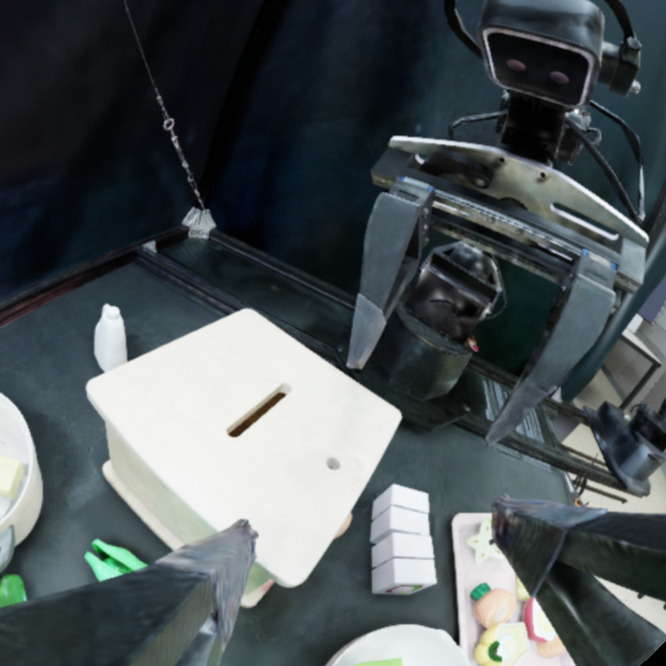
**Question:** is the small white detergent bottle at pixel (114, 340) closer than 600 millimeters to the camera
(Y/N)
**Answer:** Y

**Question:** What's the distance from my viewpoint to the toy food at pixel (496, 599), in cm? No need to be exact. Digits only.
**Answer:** 20

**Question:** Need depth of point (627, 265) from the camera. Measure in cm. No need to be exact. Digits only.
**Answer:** 12

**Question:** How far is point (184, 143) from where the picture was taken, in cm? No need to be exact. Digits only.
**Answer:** 43

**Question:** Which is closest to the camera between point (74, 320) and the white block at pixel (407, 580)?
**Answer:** white block at pixel (407, 580)

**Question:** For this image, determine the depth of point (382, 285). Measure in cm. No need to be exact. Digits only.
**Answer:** 14

